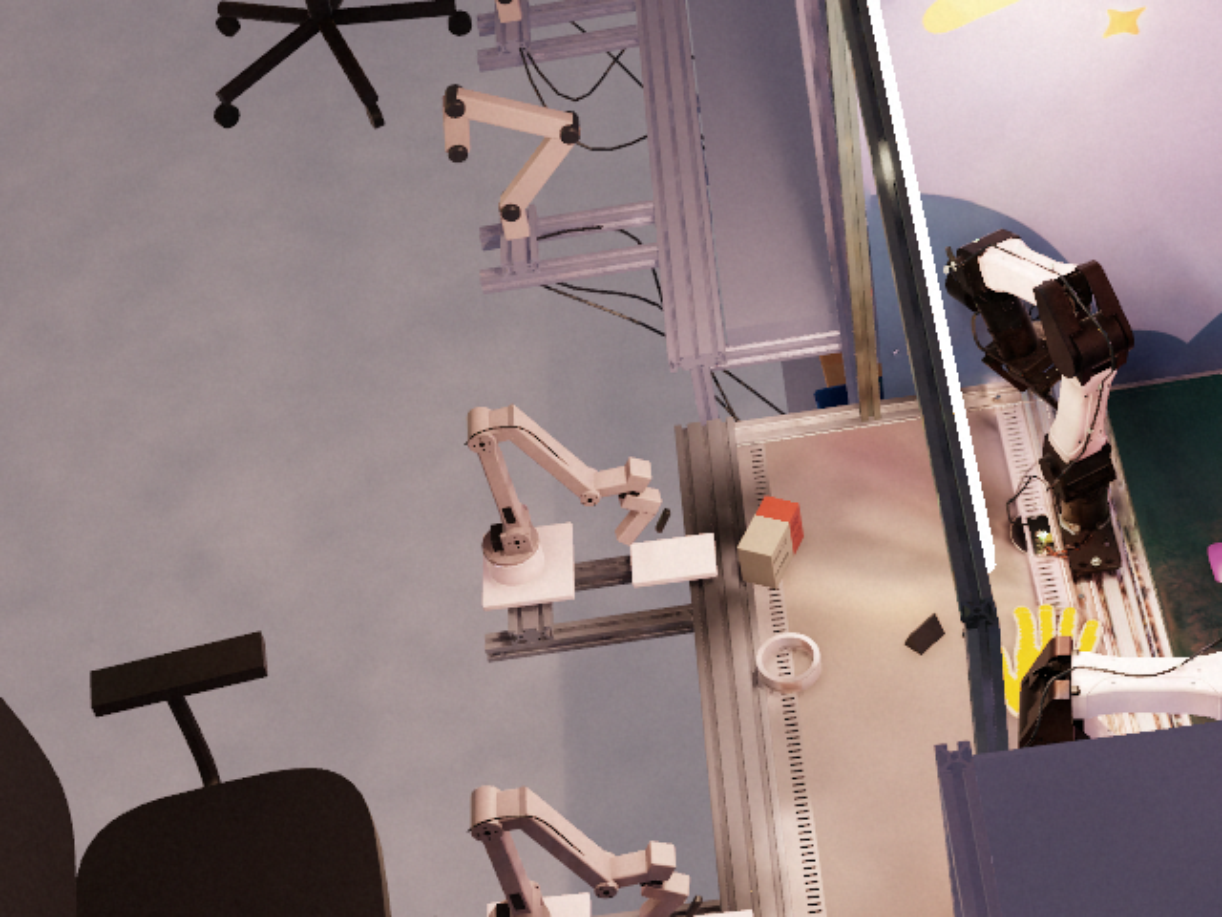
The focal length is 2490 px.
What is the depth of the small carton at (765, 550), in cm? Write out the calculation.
Physical size ≈ 12.6 cm
Endpoints: (750, 582), (790, 502)
Size in pixels = √((790 - 750)² + (582 - 502)²) = 89 px
Distance = focal length × physical size / size in pixels = 2490 × 12.6 / 89 = 352.5 cm
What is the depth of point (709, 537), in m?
3.559
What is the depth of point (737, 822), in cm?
323.6
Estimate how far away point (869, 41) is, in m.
2.765
